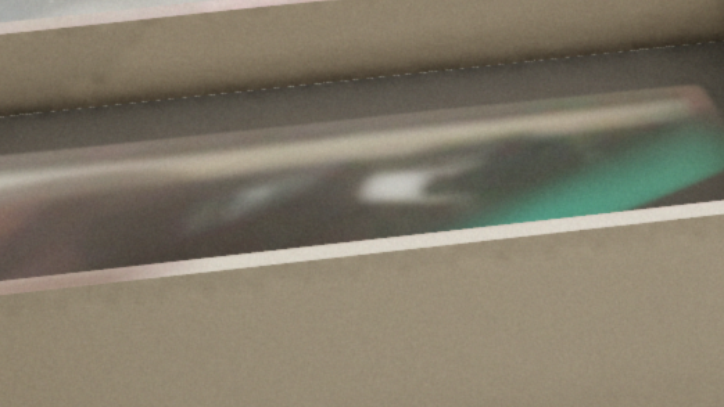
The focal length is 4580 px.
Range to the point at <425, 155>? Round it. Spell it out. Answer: Two hundred fifty-six centimetres.
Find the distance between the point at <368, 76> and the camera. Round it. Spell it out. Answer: Two hundred sixty-six centimetres.
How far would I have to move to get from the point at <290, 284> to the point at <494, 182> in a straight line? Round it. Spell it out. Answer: Twenty centimetres.
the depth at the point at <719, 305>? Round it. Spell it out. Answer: Two hundred forty-four centimetres.
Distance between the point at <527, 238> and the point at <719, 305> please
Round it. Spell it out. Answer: Twelve centimetres.
